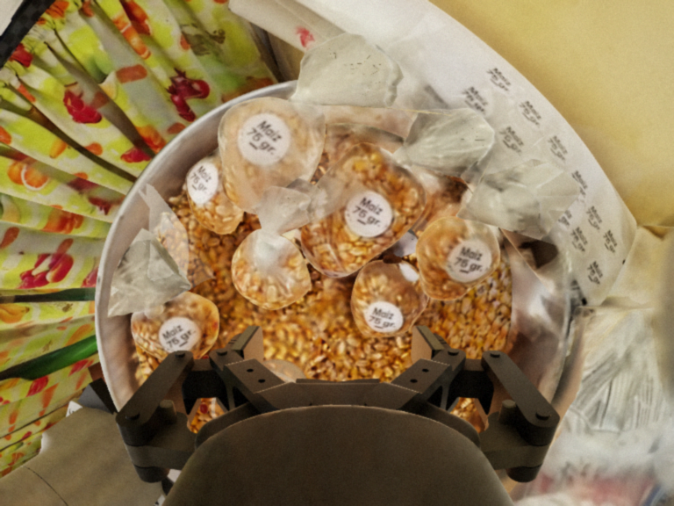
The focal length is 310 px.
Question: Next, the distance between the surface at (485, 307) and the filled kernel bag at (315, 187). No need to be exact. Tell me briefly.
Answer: Around 8 inches, point to point.

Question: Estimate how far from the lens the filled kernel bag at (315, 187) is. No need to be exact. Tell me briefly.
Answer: Maybe 7 inches.

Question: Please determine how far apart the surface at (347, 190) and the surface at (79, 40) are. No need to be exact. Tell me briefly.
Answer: About 14 inches apart.

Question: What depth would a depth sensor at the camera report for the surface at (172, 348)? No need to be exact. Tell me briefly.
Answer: About 8 inches from the camera.

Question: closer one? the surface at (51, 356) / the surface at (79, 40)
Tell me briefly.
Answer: the surface at (79, 40)

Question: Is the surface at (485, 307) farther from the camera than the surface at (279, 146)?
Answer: Yes.

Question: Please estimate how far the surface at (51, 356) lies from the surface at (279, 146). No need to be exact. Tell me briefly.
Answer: About 36 inches apart.

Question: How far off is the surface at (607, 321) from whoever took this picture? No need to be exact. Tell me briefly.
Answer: 6 inches, roughly.

